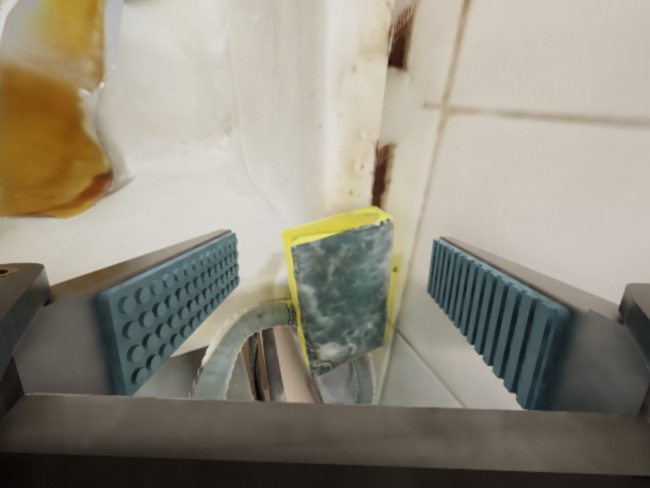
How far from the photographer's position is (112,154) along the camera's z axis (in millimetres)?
324

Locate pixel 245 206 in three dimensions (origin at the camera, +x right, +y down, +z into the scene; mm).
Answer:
(-84, -40, 289)

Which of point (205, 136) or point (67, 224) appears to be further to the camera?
point (205, 136)

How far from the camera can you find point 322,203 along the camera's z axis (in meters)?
0.168

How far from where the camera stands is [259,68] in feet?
0.733

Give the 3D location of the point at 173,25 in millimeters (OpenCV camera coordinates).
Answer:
(-164, -238, 301)

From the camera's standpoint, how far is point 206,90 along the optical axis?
338mm

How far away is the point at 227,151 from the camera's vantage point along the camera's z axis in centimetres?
37.6

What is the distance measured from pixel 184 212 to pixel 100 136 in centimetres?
14.2

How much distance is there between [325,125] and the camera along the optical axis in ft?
0.477

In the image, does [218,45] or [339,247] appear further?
[218,45]

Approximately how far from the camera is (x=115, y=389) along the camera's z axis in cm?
5.1

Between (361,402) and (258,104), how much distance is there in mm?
288

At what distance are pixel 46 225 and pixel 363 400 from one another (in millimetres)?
323

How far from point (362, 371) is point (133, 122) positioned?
374 millimetres

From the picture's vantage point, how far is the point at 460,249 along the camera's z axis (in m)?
0.085

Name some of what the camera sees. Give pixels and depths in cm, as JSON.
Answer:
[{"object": "grey drain hose", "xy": [218, 380], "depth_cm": 13.8}]
